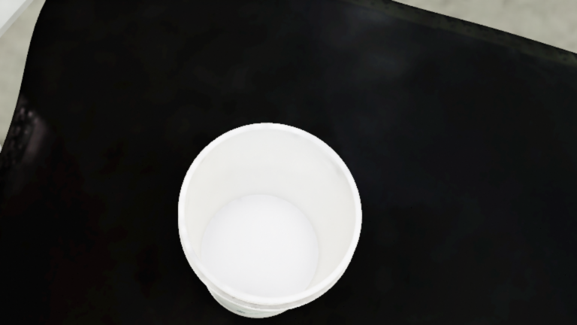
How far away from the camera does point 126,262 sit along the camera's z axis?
0.865 meters

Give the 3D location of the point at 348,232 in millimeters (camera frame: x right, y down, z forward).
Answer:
(25, 29, 784)

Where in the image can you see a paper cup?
(249, 228)

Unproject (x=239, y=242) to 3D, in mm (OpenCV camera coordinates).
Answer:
(-22, 36, 848)

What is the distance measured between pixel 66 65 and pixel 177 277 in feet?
0.373

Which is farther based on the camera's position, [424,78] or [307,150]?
[424,78]

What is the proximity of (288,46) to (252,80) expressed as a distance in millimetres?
25

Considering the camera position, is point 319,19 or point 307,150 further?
point 319,19

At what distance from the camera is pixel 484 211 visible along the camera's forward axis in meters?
0.880

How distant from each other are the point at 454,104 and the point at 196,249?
15.4cm

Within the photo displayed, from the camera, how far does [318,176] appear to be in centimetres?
80.5

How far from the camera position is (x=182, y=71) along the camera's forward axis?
0.888 metres

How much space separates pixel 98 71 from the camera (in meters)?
0.885

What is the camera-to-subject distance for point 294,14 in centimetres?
89.8

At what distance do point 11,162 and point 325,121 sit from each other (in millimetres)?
147

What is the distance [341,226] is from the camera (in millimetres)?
799

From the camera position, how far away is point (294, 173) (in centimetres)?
81.9
